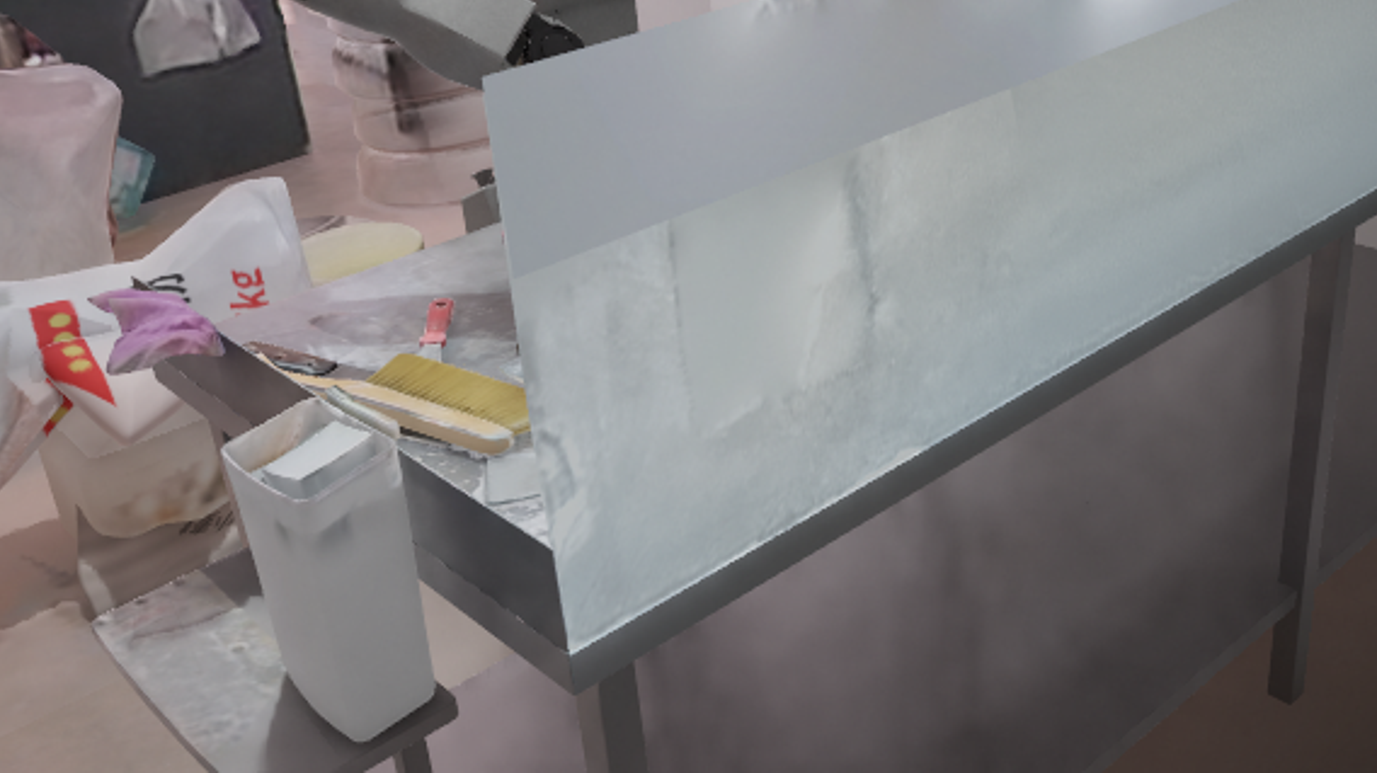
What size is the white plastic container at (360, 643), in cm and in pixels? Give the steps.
Actual size: about 28.4 cm
Edges: (295, 405), (390, 726)
Size in the image = sqrt((390 - 295)^2 + (726 - 405)^2) = 335 px
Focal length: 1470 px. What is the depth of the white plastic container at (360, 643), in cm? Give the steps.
Distance = focal length * actual size / size in the image = 1470 * 28.4 / 335 = 124.6 cm
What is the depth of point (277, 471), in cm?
119.0
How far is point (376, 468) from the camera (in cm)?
115.1
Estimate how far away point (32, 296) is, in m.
2.46
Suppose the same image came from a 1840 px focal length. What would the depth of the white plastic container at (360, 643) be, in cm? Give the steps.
Distance = focal length * actual size / size in the image = 1840 * 28.4 / 335 = 156.0 cm
